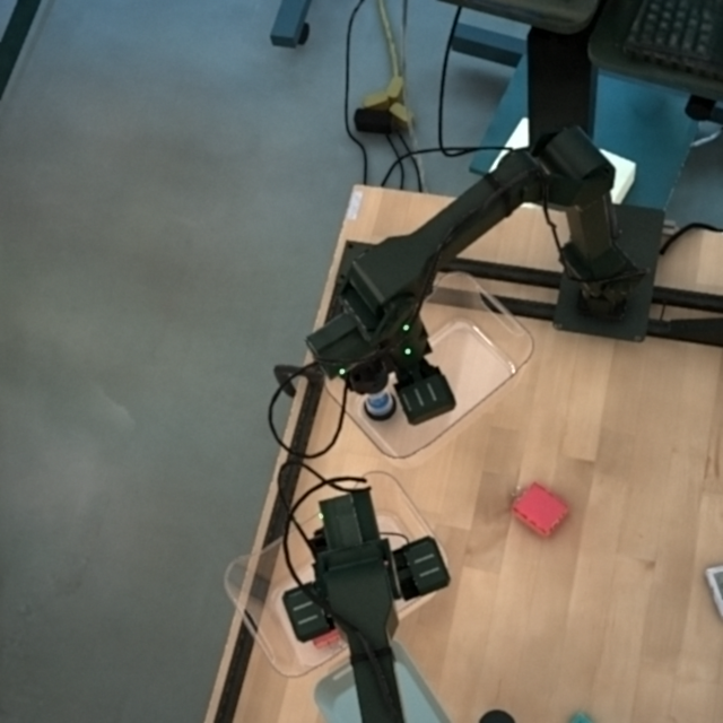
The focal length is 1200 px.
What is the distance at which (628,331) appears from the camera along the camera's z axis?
5.398 ft

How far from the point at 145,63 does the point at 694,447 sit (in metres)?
1.896

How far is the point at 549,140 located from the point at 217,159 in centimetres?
161.5

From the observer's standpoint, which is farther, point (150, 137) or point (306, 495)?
point (150, 137)

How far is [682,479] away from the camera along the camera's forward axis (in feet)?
5.163

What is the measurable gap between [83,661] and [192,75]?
1.420 metres

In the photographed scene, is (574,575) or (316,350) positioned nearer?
(316,350)

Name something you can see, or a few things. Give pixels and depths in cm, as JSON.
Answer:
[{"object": "red plug charger", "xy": [546, 516], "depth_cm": 154.9}, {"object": "yellow power splitter", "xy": [397, 84], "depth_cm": 280.2}]

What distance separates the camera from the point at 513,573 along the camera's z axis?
1552 millimetres

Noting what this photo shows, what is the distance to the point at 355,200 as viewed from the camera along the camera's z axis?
1819mm

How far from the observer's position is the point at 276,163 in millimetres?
2797

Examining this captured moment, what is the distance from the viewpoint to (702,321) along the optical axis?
1619mm

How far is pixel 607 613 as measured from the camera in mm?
1515

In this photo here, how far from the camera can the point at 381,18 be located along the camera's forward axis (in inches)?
115.51

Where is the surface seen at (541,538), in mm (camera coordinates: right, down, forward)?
(235, 231, 1566)

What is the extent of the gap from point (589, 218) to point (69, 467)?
4.919ft

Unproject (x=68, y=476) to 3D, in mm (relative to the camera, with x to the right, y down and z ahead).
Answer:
(-619, 242, 2535)

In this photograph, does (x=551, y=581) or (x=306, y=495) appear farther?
(x=551, y=581)
